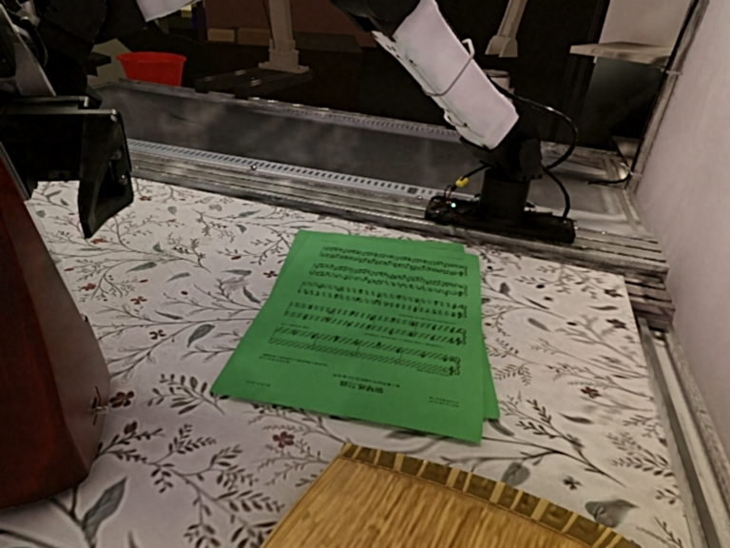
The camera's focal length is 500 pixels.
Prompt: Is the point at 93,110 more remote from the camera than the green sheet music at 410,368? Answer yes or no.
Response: No

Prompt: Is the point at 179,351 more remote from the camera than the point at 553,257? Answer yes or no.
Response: No

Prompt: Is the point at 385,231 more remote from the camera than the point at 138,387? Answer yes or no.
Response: Yes

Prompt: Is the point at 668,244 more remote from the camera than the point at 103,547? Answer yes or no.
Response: Yes

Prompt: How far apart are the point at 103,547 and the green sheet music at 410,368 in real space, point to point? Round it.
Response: Approx. 24 cm

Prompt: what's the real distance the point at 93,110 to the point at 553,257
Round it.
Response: Approx. 56 cm

